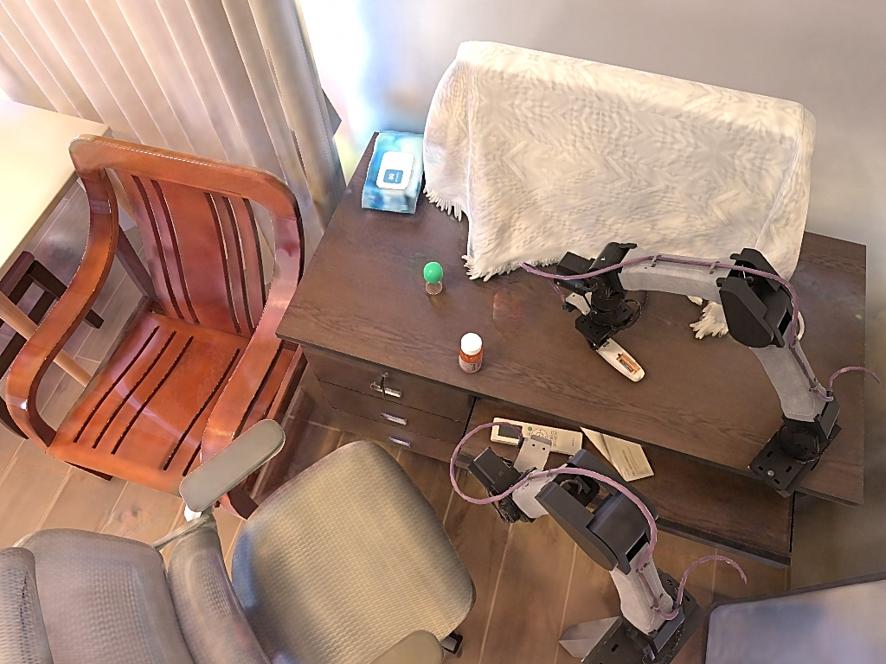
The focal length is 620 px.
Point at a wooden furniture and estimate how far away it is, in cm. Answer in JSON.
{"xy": [439, 449], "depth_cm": 181.1}
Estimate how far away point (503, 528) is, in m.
1.858
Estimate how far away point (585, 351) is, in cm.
130.2
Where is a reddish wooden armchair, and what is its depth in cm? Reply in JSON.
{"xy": [156, 425], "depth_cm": 167.0}
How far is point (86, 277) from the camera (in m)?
1.650
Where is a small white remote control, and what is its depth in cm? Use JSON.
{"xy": [612, 349], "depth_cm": 127.2}
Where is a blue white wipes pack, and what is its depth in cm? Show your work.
Location: (390, 187)
Edges: (368, 168), (422, 174)
Span in the image = √((422 − 368)² + (174 − 168)²) = 54 px
True span ≈ 13.1 cm
Distance from the camera = focal length × true span / span in the image = 620 × 13.1 / 54 = 150.4 cm
